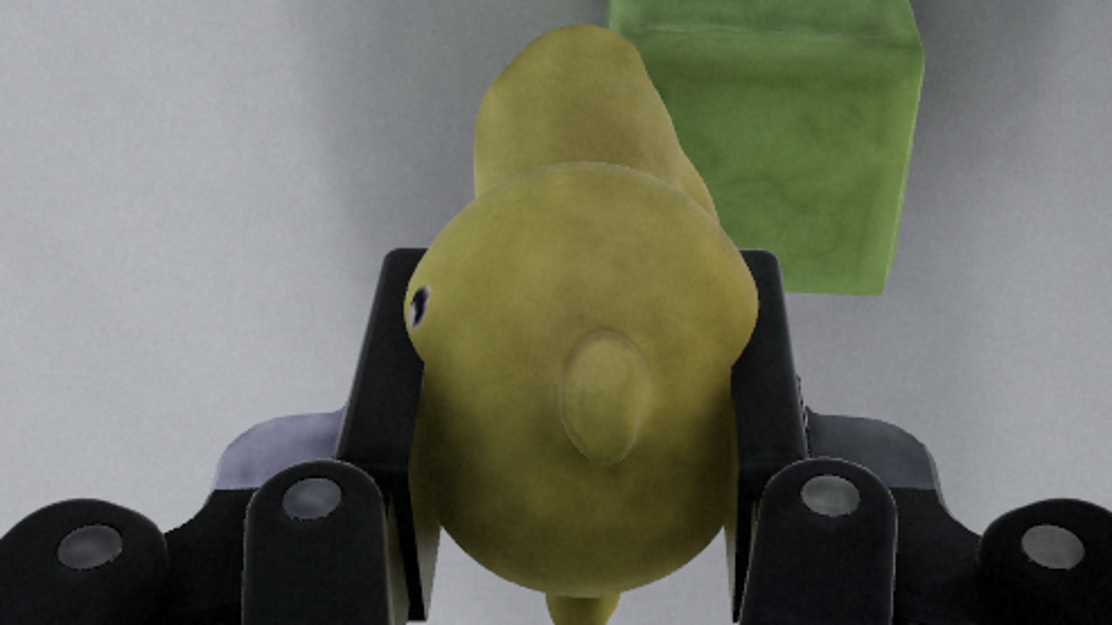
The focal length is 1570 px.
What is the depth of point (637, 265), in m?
0.152
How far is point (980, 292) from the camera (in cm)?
36.0
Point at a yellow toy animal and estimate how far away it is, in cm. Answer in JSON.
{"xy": [528, 326], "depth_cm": 14.9}
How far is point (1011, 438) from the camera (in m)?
0.385
